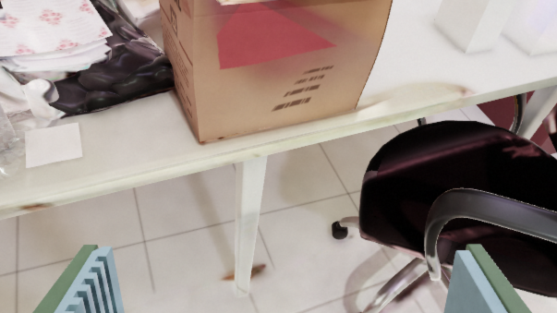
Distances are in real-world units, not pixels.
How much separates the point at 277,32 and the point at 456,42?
1.869 ft

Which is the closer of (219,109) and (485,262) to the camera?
(485,262)

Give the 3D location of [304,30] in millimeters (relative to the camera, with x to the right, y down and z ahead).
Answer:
(39, -187, 671)

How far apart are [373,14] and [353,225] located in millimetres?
822

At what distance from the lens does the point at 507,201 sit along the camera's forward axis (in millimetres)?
784

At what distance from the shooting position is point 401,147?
113.3cm

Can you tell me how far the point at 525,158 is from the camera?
1.144 metres

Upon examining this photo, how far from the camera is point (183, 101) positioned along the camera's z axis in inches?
31.39

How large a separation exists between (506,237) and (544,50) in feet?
1.474

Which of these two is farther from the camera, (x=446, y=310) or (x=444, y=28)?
(x=444, y=28)

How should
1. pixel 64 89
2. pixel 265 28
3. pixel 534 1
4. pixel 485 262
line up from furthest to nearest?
1. pixel 534 1
2. pixel 64 89
3. pixel 265 28
4. pixel 485 262

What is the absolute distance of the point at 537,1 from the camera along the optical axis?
0.997 metres

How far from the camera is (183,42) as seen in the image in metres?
0.666

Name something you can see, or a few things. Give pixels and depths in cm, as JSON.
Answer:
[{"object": "white sheet", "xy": [66, 149], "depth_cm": 71.7}, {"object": "black bag", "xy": [139, 58], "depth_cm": 85.3}]

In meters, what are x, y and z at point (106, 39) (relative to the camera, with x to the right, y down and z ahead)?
(-0.325, -0.222, 0.857)

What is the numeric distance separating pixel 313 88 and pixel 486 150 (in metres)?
0.618

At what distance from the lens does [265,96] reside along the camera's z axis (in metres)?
0.737

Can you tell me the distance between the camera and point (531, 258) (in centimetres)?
94.7
